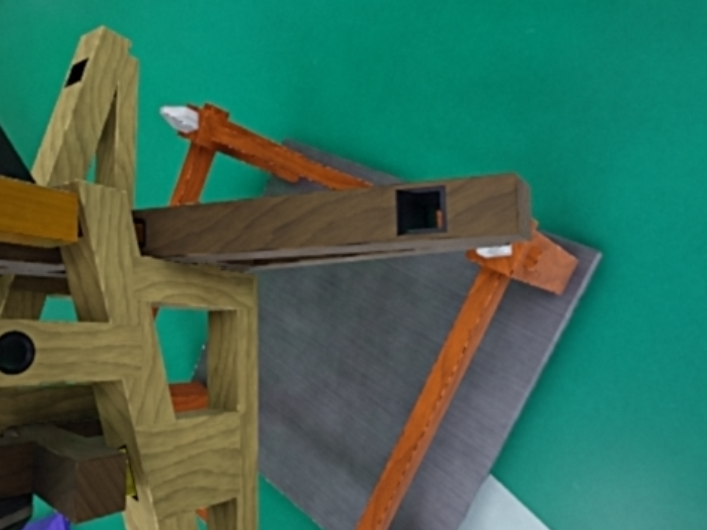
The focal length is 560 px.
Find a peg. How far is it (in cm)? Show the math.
Pixel: (21, 209)
Edge pixels: (14, 243), (23, 180)
Apparent span = sqrt((23 - 14)^2 + (243 - 180)^2) = 64 px
Actual span ≈ 1.5 cm
Depth = focal length * actual span / apparent span = 560 * 1.5 / 64 = 13.1 cm
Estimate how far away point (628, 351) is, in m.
0.231
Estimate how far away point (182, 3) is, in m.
0.413
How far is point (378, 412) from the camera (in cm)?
28.4
